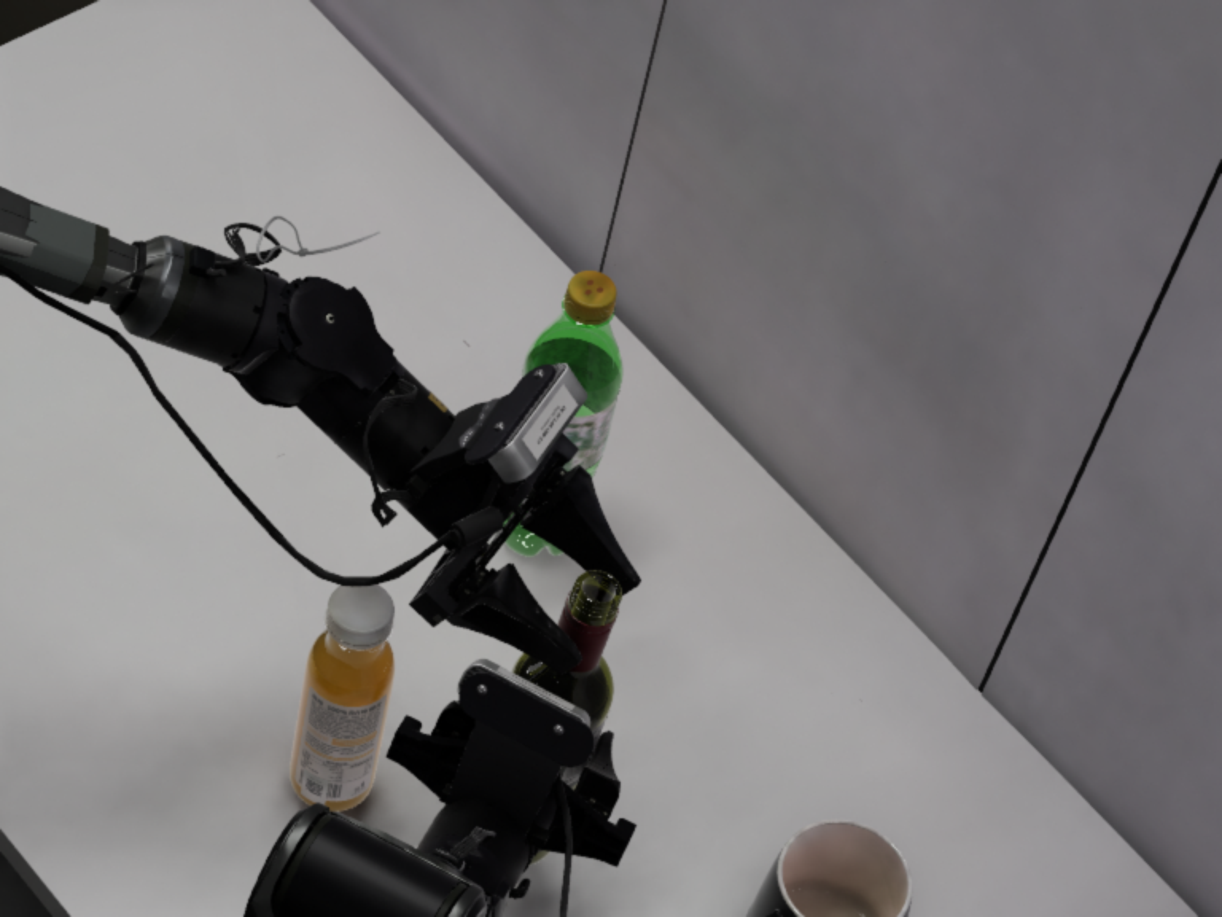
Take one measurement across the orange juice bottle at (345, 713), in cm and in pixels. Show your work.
Physical size ≈ 5.2 cm
Endpoints: (299, 706), (386, 721)
Size in the image = √((386 − 299)² + (721 − 706)²) = 88 px
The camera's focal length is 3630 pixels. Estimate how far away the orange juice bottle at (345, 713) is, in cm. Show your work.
Depth = focal length × physical size / size in the image = 3630 × 5.2 / 88 = 214.5 cm
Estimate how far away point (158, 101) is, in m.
2.544
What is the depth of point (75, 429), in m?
2.362
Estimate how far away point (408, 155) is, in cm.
255.0
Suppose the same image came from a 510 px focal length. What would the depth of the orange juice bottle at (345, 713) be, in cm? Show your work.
Depth = focal length × physical size / size in the image = 510 × 5.2 / 88 = 30.1 cm
